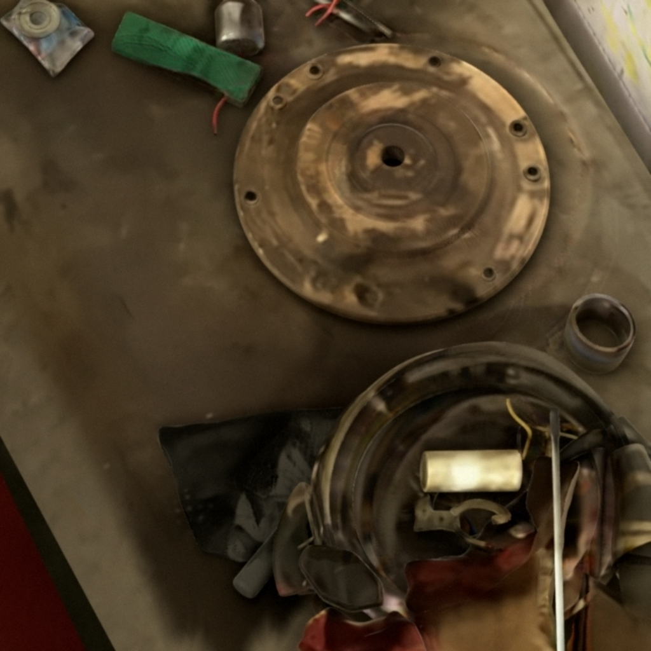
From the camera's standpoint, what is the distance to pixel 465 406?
1604mm

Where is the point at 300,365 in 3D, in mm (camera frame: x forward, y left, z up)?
(1643, 17, -28)

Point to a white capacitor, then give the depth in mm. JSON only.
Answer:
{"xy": [449, 472], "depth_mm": 1573}

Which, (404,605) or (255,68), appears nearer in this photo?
(404,605)

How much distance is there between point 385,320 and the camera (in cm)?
163.7

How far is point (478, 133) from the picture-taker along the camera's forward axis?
1675 mm

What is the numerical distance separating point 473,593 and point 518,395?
0.150 m

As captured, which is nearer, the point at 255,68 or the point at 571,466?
the point at 571,466

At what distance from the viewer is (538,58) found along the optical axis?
175.5cm

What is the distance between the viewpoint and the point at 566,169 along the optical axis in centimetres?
171.6

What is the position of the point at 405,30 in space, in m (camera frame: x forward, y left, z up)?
(1.760, -0.060, 0.219)

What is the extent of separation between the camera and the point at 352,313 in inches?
64.42

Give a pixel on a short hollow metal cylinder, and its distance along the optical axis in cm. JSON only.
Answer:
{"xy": [597, 335], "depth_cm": 165.7}

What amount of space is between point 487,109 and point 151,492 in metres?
0.369

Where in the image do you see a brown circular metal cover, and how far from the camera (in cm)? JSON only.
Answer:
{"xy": [470, 186], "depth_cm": 165.6}

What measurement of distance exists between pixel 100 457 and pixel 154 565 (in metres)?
0.087

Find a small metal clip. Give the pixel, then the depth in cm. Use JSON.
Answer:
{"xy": [436, 517], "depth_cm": 156.5}

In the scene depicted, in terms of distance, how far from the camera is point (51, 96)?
1.724 m

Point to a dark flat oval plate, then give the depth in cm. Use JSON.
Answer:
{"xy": [355, 592], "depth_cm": 151.7}

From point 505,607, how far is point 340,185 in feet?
1.067

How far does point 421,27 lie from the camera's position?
1.762 meters
